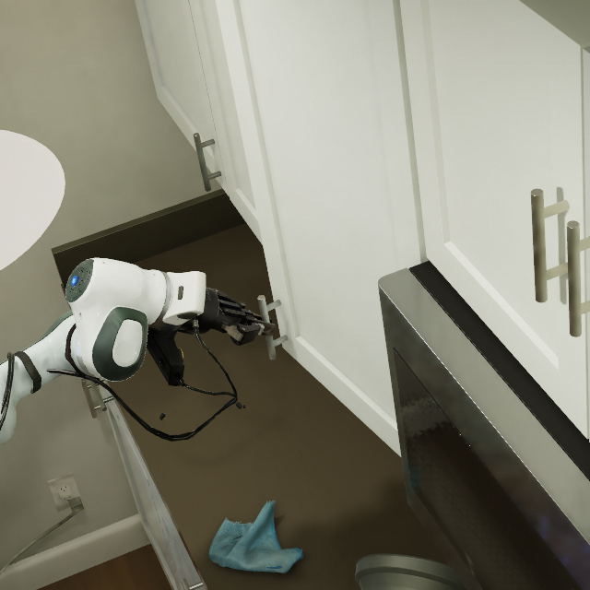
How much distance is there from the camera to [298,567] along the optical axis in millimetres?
2563

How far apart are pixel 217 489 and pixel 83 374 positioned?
68.5cm

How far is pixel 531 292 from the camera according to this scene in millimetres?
1494

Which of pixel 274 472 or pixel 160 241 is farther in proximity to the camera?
pixel 160 241

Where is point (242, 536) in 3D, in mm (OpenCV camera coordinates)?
(-96, 445, 2588)

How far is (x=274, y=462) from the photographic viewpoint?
278.2 cm

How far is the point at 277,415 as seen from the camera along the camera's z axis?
2887 mm

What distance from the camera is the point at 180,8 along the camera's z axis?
258.8 centimetres

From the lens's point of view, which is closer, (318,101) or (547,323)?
(547,323)

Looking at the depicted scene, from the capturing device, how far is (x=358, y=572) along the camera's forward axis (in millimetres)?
2332

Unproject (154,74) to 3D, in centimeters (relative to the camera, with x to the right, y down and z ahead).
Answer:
(-30.1, -47.2, 301.0)

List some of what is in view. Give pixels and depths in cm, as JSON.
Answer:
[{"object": "blue cloth", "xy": [224, 549], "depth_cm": 259.3}]

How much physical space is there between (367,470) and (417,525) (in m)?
0.18

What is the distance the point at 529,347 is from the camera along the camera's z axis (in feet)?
5.03

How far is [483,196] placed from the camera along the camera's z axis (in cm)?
152.7

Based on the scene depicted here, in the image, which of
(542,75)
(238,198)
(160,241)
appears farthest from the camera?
(160,241)

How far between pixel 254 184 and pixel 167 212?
122.0 centimetres

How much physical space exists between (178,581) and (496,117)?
2105mm
